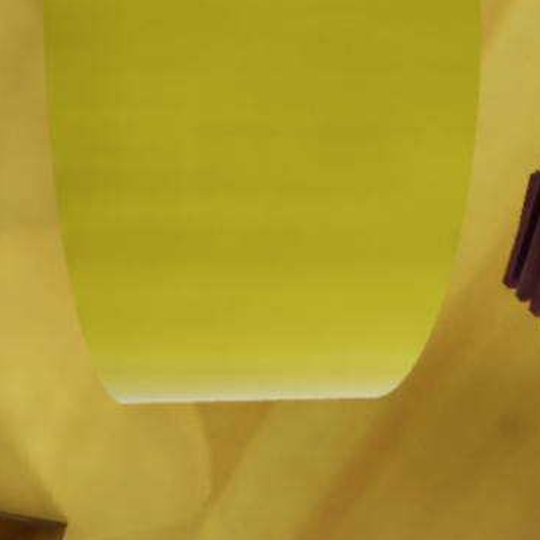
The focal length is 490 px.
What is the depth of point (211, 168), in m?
0.06
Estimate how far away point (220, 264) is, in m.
0.07
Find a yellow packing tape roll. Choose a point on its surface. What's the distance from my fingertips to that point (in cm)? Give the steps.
Where the fingertips would meet: pixel (231, 227), depth ≈ 8.0 cm
Yellow packing tape roll: pixel (256, 147), depth ≈ 5.9 cm
Forward = object depth − fingertip depth = 5.9 − 8.0 = -2.1 cm
Right of the fingertips ≈ 0.3 cm
Down from the fingertips ≈ -0.9 cm
Total distance = √(forward² + right² + down²) = √((-2.1)² + 0.3² + (-0.9)²) = 2.3 cm
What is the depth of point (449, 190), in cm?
6.2
